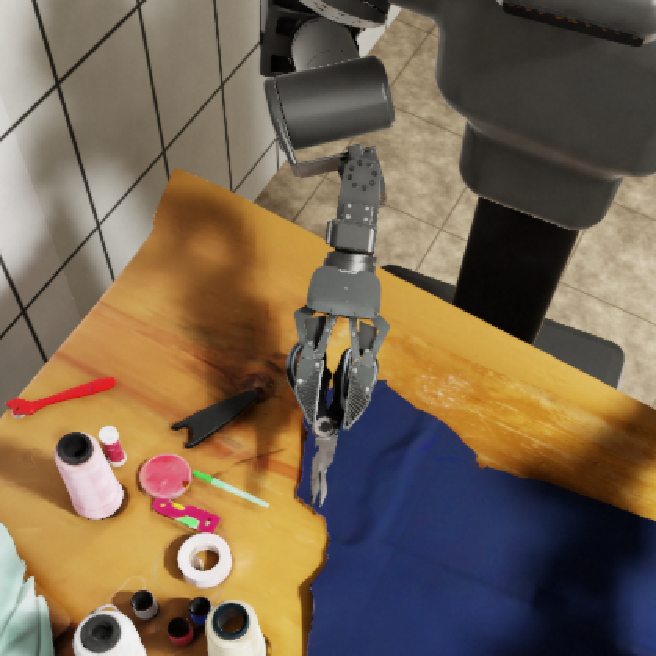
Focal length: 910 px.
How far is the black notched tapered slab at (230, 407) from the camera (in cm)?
107.0
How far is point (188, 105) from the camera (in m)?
1.77
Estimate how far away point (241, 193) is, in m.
2.20
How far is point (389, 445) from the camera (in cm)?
107.5
